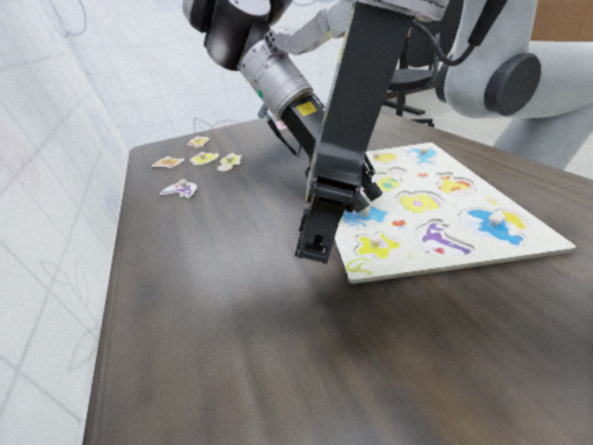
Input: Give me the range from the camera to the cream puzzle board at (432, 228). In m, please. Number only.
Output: 0.343
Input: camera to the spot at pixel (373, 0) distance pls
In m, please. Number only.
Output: 0.120
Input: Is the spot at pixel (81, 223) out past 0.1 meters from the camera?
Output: yep
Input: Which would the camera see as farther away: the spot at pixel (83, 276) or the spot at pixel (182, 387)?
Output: spot at pixel (83, 276)
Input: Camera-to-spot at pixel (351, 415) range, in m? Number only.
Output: 0.198
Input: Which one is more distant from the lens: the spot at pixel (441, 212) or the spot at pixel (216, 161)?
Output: spot at pixel (216, 161)
